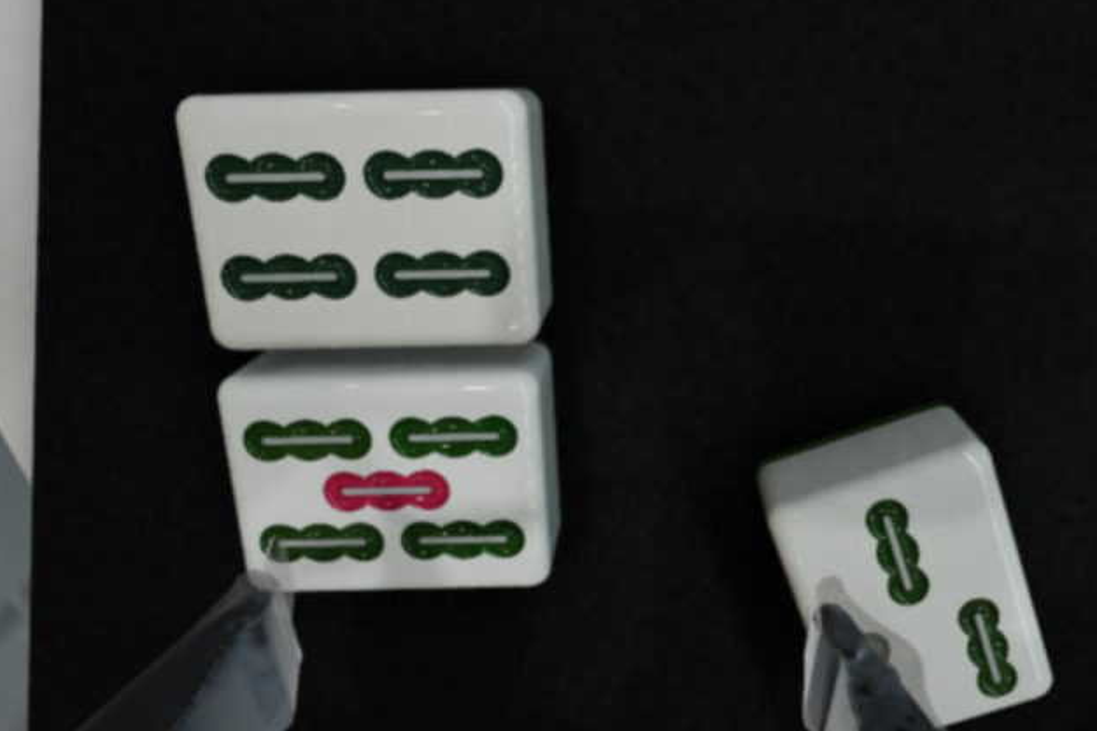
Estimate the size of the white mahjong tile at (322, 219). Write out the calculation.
Real size ≈ 4.5 cm
Endpoints: (192, 222), (548, 215)
Size in the image = √((548 - 192)² + (222 - 215)²) = 356 px
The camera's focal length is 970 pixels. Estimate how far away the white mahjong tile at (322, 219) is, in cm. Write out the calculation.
Distance = focal length × real size / size in the image = 970 × 4.5 / 356 = 12.3 cm
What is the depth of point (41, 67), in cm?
14.0
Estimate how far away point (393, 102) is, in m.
0.120
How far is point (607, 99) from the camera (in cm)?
14.1
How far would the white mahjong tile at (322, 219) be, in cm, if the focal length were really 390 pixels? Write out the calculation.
Distance = focal length × real size / size in the image = 390 × 4.5 / 356 = 4.9 cm
